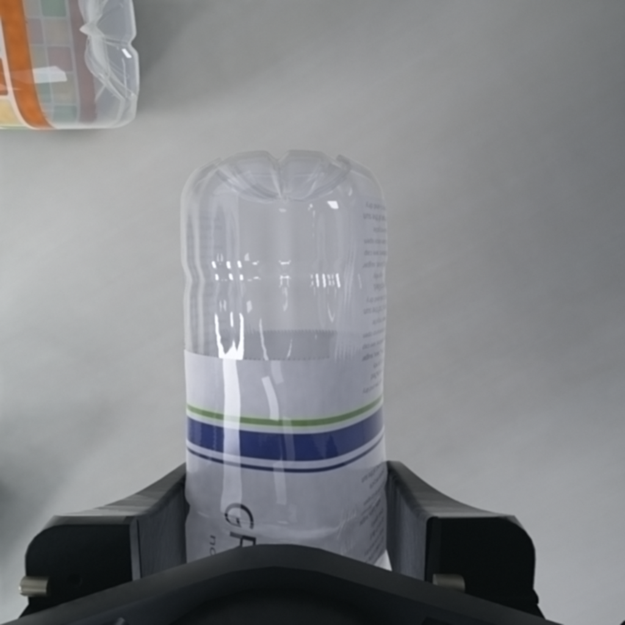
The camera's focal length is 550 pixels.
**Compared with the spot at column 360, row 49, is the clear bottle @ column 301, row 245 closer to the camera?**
yes

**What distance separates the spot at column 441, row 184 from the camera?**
24.6 centimetres

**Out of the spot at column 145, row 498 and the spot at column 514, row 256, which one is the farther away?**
the spot at column 514, row 256

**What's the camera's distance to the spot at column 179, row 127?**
23.1 centimetres

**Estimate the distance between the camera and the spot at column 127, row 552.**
12.1 centimetres

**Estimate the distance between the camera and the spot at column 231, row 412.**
14.9 centimetres

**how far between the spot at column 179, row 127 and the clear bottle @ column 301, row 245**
12.1 centimetres

